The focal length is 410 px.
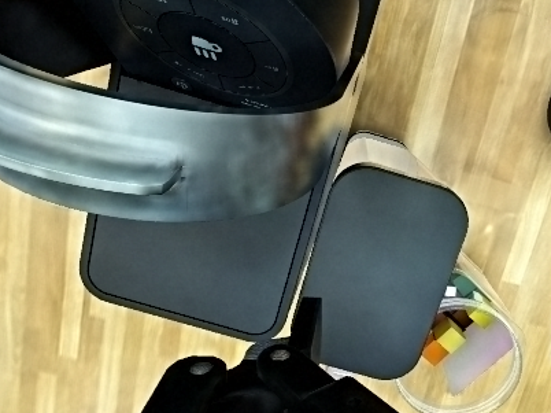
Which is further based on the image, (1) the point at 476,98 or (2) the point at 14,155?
(1) the point at 476,98

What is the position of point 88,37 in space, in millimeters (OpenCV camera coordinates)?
(-77, -74, 193)

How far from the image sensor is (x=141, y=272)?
24.7cm

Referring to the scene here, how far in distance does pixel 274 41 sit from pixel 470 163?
1.345 feet

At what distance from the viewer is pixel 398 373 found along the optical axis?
0.230 m

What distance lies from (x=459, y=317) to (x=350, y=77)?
416mm

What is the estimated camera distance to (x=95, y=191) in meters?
0.113

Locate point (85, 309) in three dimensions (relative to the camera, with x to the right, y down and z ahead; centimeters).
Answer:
(-25.6, 14.3, 64.1)

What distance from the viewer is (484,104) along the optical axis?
45.7 centimetres

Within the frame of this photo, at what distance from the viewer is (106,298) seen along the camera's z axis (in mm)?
256

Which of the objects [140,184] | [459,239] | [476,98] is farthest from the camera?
[476,98]

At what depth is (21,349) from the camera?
0.679 metres

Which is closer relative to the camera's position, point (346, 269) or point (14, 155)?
point (14, 155)

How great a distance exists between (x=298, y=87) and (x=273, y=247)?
0.296 ft

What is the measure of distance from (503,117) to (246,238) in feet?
1.291

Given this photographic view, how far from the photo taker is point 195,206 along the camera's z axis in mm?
117

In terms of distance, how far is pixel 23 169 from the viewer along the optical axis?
3.95 inches
